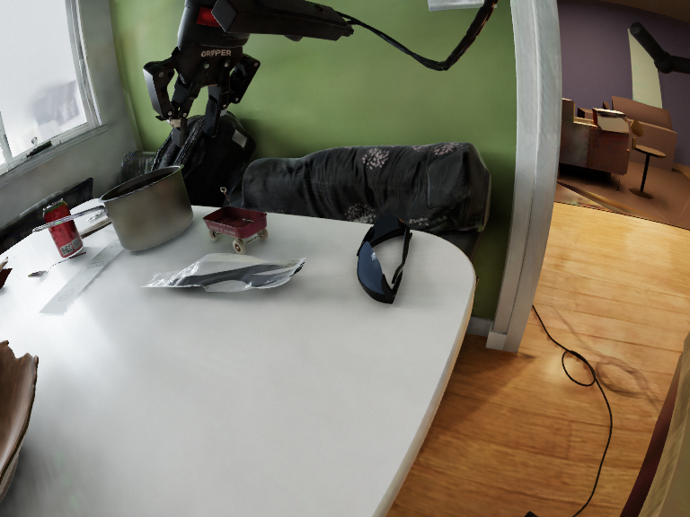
How much distance separates the camera from the metal pot at <137, 225>? I need it in centimetres. Tell me briefly. Answer: About 43.7 cm.
Tell me the distance from the camera to the white paper at <104, 258>. I need it in centimetres. Tell me briefly. Answer: Looks like 46.5 cm.
I'm trying to figure out if the black sunglasses at <396, 226> or the red toy at <226, 217> is closer to the camera. Which? Answer in a sentence. Answer: It looks like the black sunglasses is nearer.
For the plastic packet at <234, 267> and the point at <474, 55>, whose distance to the camera is larger? Answer in a sentence. Answer: It's the point at <474, 55>.
I need the actual distance from the point at <172, 197> to the black sunglasses at <396, 226>, not the on-screen one. I need it in centimetres. Tell me briefly. Answer: 36.7 cm or so.
